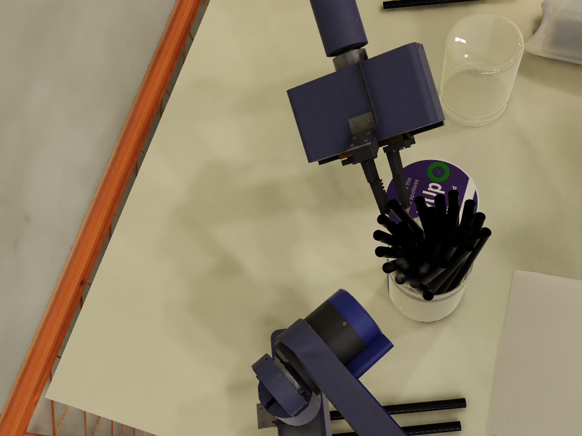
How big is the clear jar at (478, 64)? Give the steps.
Physical size ≈ 15.6 cm
Endpoints: (461, 124), (494, 13)
Apparent size = √((494 − 461)² + (124 − 13)²) = 116 px
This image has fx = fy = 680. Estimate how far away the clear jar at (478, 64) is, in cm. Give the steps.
Depth = focal length × physical size / apparent size = 680 × 15.6 / 116 = 91.4 cm
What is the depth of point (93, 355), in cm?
90.1
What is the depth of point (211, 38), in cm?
106.0
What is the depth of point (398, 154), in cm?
73.1
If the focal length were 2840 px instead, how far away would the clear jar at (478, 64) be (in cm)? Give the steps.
Depth = focal length × physical size / apparent size = 2840 × 15.6 / 116 = 381.9 cm
